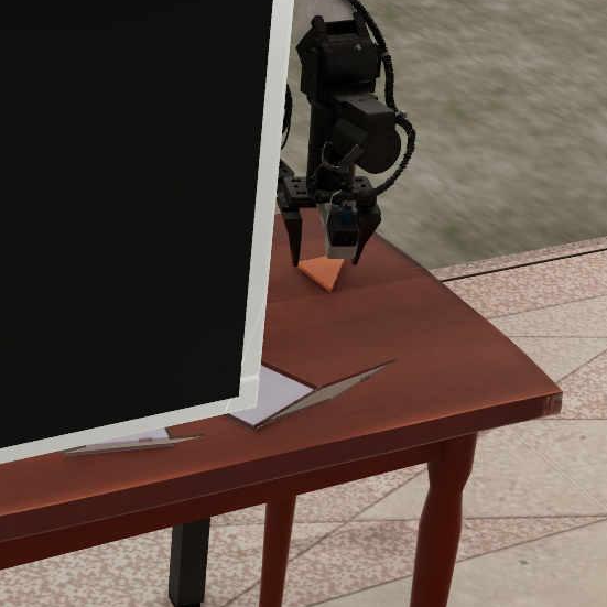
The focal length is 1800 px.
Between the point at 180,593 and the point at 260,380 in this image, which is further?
the point at 180,593

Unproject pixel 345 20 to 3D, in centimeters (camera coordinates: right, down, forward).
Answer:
(4.7, -32.0, 204.1)

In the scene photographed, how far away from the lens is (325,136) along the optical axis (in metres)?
2.062

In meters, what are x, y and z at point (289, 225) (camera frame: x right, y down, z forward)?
(-0.017, -0.091, 2.095)

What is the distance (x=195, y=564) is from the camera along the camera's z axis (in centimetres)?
263.4

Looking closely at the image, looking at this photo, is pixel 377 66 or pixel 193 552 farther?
pixel 193 552

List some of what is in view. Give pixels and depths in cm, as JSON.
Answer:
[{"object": "clear tangram case", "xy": [283, 389], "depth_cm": 191.5}]

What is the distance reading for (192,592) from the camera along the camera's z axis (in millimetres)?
2657

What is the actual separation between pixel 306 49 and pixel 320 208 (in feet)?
0.596

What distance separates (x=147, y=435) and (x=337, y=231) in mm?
357

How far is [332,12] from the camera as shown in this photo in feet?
6.683

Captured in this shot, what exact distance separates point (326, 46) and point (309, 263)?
291mm

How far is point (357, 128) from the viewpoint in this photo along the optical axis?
2005 mm

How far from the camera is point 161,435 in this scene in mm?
1812

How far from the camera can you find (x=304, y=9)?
204.2 cm

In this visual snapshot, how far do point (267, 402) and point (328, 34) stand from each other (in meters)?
0.450

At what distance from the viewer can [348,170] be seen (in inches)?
82.13
